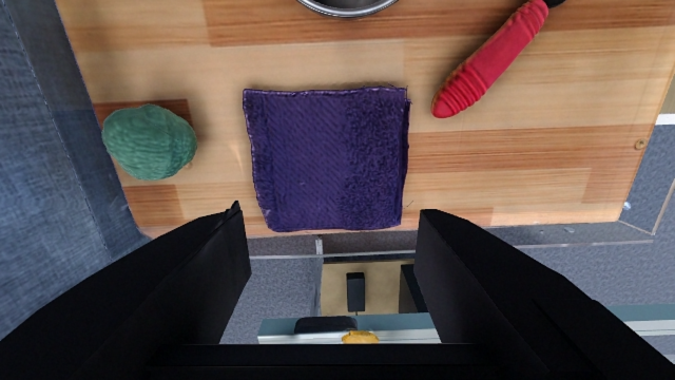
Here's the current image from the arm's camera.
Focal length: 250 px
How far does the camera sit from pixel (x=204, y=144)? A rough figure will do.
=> 18 cm
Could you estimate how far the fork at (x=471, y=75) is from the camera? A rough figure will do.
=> 15 cm
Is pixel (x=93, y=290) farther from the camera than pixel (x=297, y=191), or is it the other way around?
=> pixel (x=297, y=191)
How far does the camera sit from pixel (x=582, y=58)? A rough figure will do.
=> 17 cm
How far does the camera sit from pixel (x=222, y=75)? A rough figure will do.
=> 17 cm
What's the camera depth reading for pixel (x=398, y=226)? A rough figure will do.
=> 21 cm
